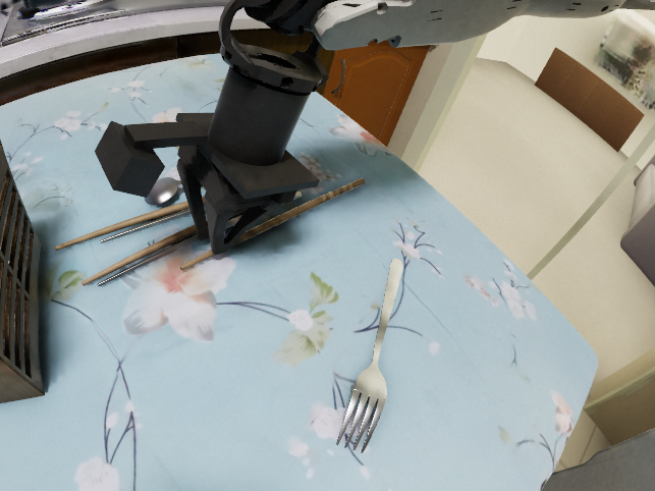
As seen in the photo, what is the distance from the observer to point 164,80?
19.28 inches

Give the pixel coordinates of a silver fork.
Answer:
(369, 381)

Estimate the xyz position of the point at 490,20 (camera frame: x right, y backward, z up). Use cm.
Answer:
(11.8, -20.6, 16.5)

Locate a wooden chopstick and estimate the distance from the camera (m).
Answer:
(282,217), 0.347 m

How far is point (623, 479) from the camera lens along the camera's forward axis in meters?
0.208

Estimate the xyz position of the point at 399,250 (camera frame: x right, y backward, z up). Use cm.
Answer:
(7.6, -36.8, -0.5)

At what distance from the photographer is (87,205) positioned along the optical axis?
304 millimetres

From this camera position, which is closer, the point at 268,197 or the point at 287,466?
the point at 287,466

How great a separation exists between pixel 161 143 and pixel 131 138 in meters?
0.018

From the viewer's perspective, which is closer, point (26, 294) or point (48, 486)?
point (48, 486)

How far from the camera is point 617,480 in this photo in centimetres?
21.5

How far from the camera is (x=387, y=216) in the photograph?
0.397 meters

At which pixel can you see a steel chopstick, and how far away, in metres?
(172, 250), 0.293 metres

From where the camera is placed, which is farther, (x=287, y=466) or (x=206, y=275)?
(x=206, y=275)

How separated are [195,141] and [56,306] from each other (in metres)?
0.185

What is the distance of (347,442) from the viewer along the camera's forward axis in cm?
22.5

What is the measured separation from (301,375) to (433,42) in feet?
0.855

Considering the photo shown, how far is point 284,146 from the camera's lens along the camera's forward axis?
0.237 m

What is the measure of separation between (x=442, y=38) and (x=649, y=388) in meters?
1.468

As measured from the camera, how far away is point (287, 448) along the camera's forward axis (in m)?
0.216
